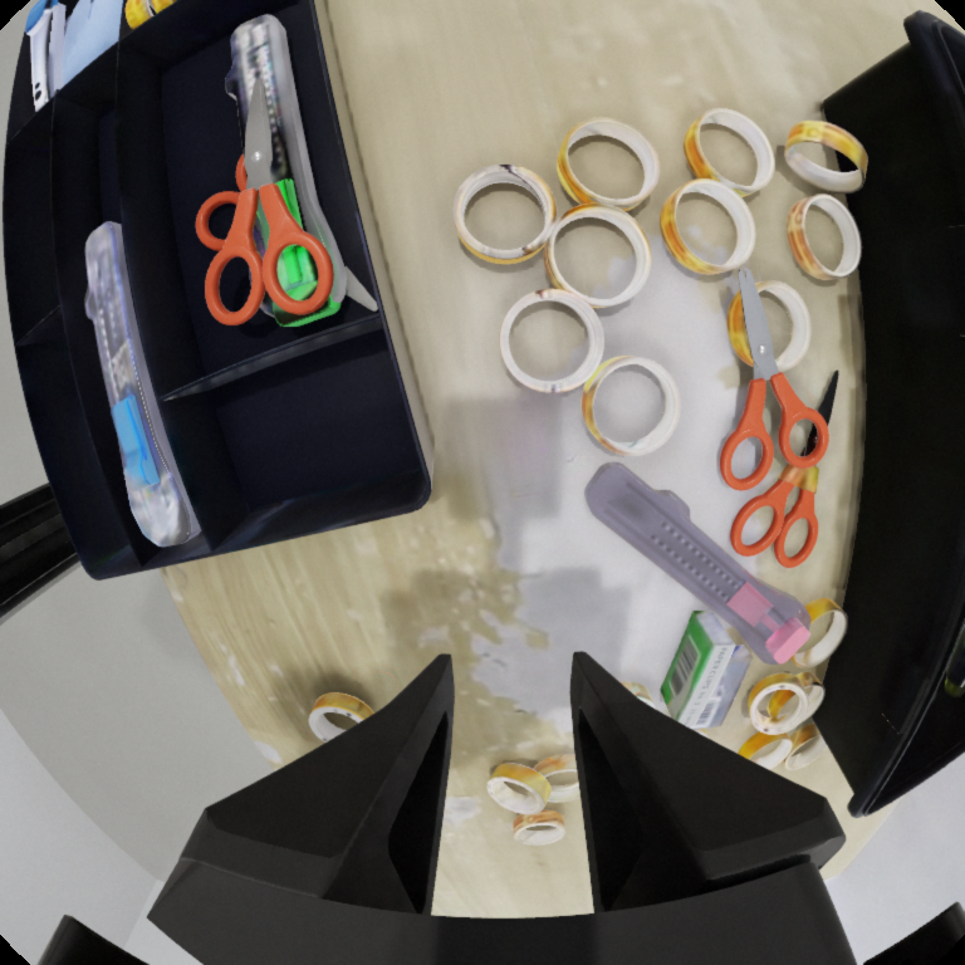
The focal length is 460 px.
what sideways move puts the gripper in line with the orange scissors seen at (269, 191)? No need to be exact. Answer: left: 8 cm
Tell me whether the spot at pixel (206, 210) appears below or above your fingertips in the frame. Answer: above
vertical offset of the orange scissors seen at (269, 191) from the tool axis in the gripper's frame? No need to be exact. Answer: up: 13 cm
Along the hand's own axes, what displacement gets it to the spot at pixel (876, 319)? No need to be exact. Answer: right: 16 cm, up: 10 cm, forward: 7 cm
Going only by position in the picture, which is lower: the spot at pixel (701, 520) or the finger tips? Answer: the finger tips
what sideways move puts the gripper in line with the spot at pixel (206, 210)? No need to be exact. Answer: left: 12 cm
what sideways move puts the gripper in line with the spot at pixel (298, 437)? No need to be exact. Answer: left: 8 cm
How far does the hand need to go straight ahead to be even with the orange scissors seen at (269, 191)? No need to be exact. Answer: 5 cm
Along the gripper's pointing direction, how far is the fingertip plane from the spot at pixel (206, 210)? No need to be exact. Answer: 7 cm
